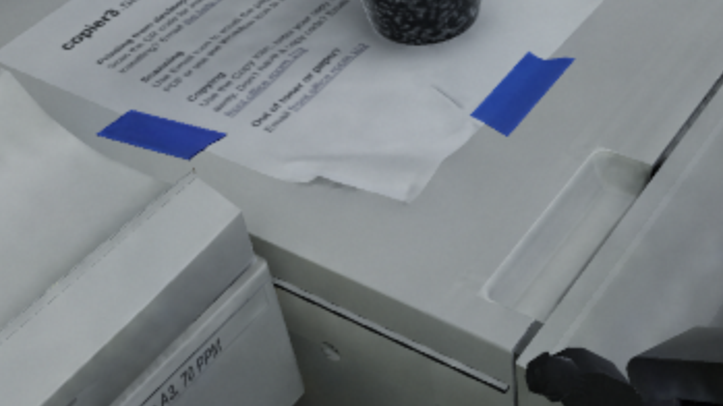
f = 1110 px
### How much distance separates the camera from the white printed paper sheet at (309, 48)? I need it in inches.
23.4 inches

### Where along the depth axis is pixel (355, 255), counting from the camera? I need it in inches.
18.9 inches

### Please tell me the depth of pixel (682, 326) as seen from the camera. I need it in inches.
18.9 inches

### quick q: pixel (417, 359) farther from cam than pixel (434, 15)? (Y/N)
N

### Estimate depth: pixel (218, 204). I need it in inches.
17.3 inches

### Give me the depth of pixel (146, 262). I need it in inches.
16.4 inches

